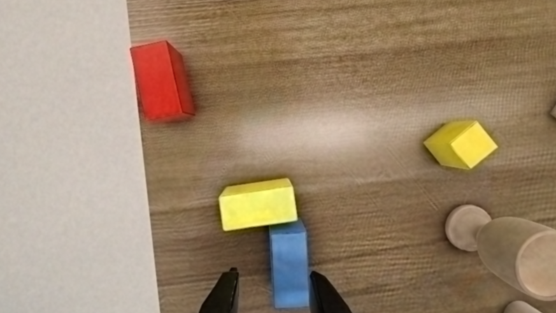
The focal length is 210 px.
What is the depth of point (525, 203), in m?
0.199
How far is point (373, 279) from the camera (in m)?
0.197
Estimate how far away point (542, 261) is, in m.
0.157
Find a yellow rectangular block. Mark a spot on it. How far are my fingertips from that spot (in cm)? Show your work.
Where the fingertips would meet: at (273, 285), depth ≈ 14.9 cm
Yellow rectangular block: at (270, 195), depth ≈ 16.8 cm
Ahead = object depth − fingertip depth = 16.8 − 14.9 = 1.9 cm
Right of the fingertips ≈ -0.2 cm
Down from the fingertips ≈ -5.9 cm
Distance = √(ahead² + right² + down²) = √(1.9² + (-0.2)² + (-5.9)²) = 6.2 cm
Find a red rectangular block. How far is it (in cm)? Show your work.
Pixel: (171, 98)
Edge pixels: (153, 42), (171, 121)
Span in pixels = √((171 − 153)² + (121 − 42)²) = 81 px
True span ≈ 6.4 cm
Distance = focal length × true span / span in pixels = 210 × 6.4 / 81 = 16.6 cm
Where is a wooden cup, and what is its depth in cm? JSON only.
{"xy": [518, 255], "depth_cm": 14.0}
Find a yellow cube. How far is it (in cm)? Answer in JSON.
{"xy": [459, 149], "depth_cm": 16.9}
